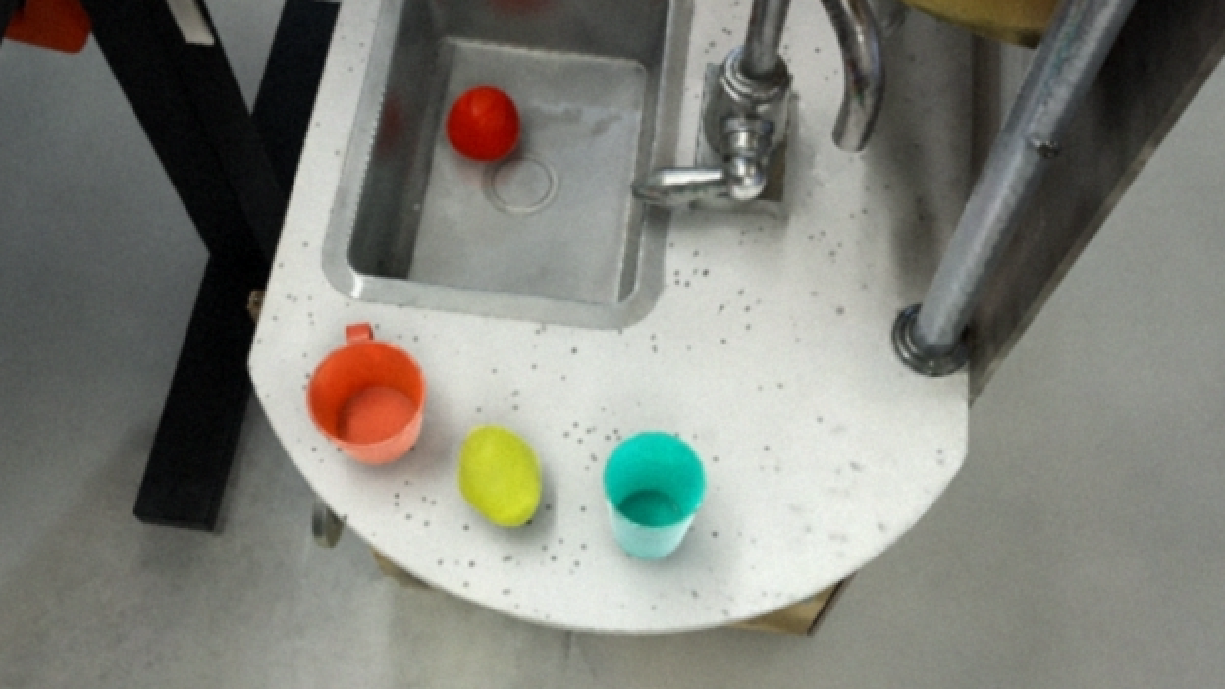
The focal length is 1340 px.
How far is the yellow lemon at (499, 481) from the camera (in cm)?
65.6
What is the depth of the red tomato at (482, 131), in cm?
81.5
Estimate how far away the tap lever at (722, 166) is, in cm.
73.2
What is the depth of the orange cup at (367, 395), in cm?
66.4
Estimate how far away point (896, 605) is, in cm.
126.2
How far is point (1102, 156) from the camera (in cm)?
54.6
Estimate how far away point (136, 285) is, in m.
1.354
